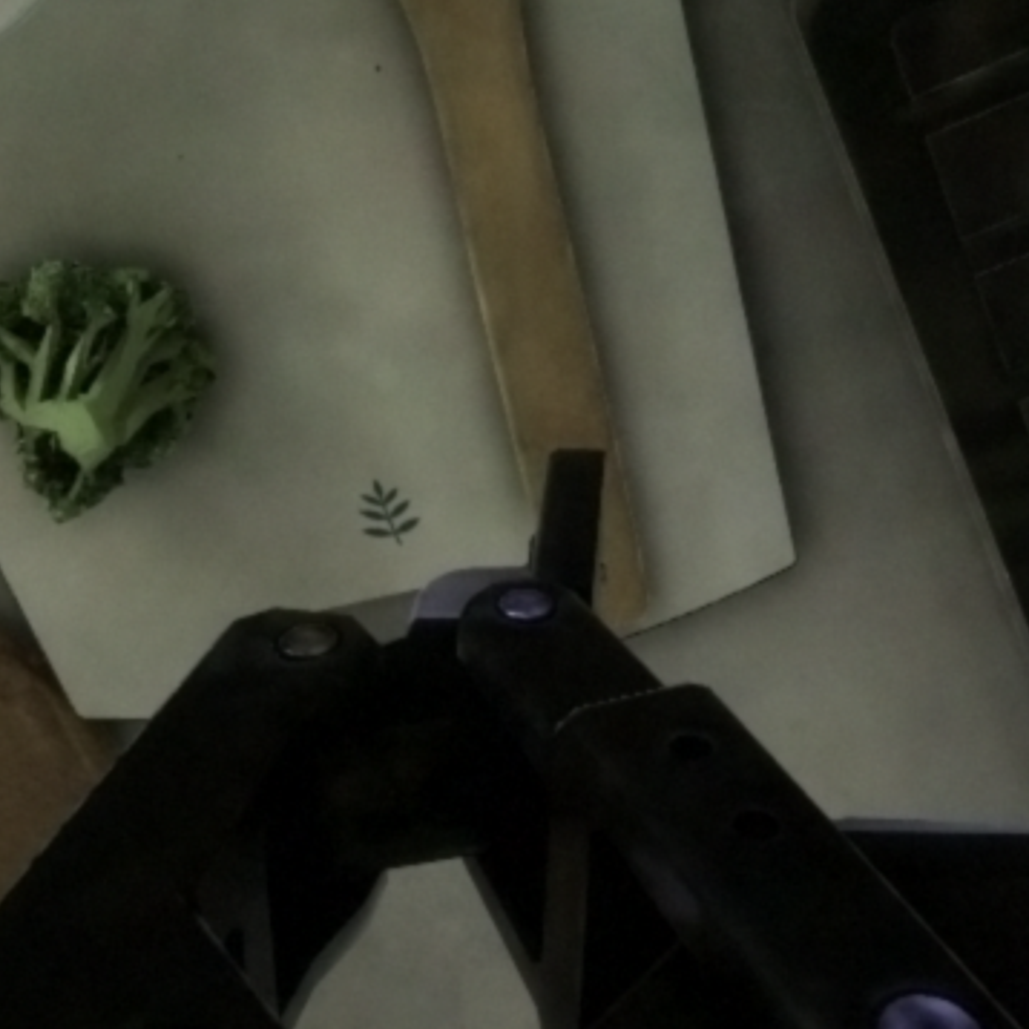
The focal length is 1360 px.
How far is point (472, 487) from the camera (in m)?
0.365
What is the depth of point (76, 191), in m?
0.324
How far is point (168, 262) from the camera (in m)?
0.333
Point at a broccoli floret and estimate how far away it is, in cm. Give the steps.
Location: (125, 409)
Edge pixels: (34, 267), (151, 468)
Apparent span = √((151 - 34)² + (468 - 267)²) = 233 px
True span ≈ 5.7 cm
Distance = focal length × true span / apparent span = 1360 × 5.7 / 233 = 33.3 cm
